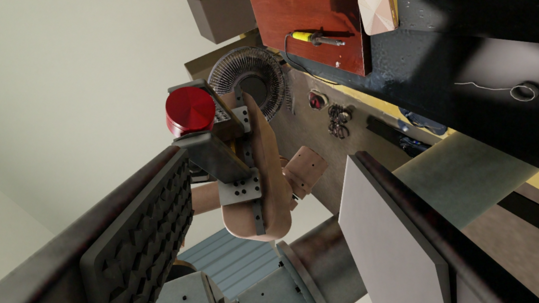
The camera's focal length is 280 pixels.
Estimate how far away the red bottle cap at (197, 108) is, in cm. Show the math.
True size: about 3.0 cm
Edge pixels: (165, 115), (215, 105)
Size in the image = sqrt((215 - 165)^2 + (115 - 105)^2) = 51 px
Depth = focal length * true size / size in the image = 280 * 3.0 / 51 = 16.5 cm
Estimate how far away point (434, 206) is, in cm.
53.0
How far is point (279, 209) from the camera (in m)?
0.27
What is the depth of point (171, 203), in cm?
7.0
